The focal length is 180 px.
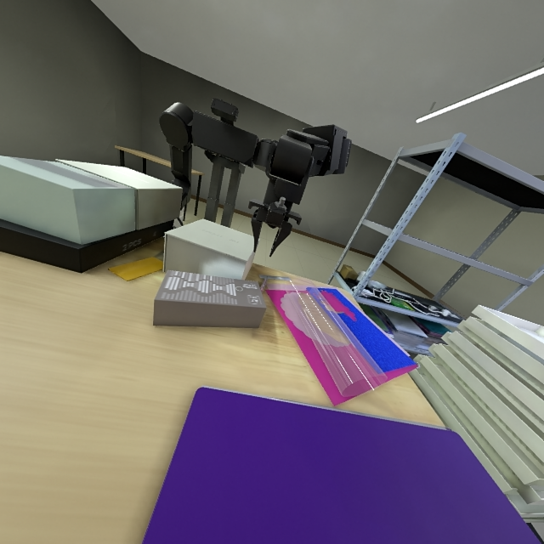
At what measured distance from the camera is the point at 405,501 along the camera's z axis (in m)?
0.199

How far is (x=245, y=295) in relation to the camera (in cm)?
36.1

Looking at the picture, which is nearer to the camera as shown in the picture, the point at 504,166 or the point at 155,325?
the point at 155,325

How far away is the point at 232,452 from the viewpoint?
189 mm

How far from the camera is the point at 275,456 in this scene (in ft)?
0.648

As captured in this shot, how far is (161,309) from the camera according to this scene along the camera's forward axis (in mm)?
289

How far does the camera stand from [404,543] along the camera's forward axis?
0.172 meters

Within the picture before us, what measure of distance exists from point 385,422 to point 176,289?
0.398 m

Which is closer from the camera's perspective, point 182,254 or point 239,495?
point 239,495

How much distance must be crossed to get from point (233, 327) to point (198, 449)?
7.24 inches

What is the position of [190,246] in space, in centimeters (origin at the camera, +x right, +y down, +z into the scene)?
(-18.2, -5.6, 39.6)

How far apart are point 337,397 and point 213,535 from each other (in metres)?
0.215

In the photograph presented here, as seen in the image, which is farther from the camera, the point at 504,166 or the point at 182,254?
the point at 504,166

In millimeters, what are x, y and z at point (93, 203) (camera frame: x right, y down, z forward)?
(-333, -128, 331)

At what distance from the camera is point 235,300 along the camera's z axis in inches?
13.29

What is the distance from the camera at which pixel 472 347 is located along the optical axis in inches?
18.09

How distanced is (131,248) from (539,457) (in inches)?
37.94
